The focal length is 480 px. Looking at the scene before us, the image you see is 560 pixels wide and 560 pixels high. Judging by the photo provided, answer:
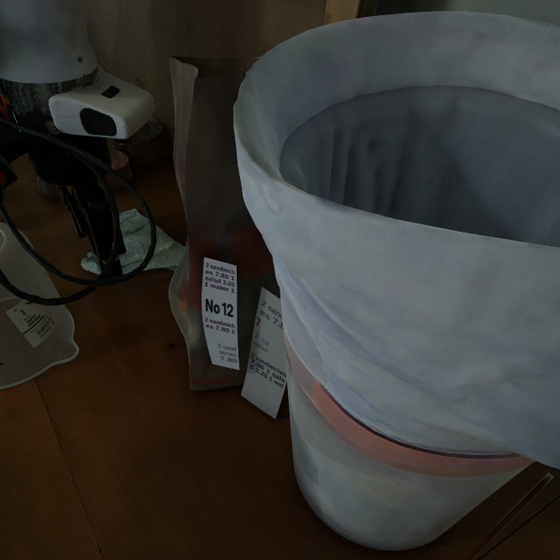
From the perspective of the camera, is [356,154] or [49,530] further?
[49,530]

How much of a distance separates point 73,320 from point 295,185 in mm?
396

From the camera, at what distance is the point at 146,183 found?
29.87 inches

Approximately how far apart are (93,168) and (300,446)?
29.8 centimetres

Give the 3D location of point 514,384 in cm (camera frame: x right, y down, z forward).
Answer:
(7.8, 3.5, 15.8)

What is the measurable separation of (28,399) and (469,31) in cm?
47.1

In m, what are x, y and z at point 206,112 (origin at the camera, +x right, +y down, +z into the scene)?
(-0.047, -0.107, 0.312)

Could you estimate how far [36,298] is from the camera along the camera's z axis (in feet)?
1.218

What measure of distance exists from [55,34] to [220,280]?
24.1 centimetres

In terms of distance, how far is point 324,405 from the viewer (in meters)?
0.256

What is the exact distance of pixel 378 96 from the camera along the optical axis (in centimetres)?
30.4

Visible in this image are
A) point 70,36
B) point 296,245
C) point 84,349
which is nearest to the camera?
point 296,245

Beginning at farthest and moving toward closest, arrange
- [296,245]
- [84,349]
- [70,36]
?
[84,349], [70,36], [296,245]

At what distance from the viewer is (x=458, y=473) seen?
0.234 metres

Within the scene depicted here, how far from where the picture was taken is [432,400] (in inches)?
7.07

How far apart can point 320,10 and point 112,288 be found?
37.2 cm

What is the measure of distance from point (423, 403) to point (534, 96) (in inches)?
8.90

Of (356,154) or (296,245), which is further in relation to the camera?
(356,154)

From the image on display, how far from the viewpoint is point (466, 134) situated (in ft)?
1.057

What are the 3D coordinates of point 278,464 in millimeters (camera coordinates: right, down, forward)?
(-1, 163, 421)

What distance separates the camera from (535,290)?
130mm

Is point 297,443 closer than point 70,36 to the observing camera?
Yes

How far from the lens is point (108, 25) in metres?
0.900
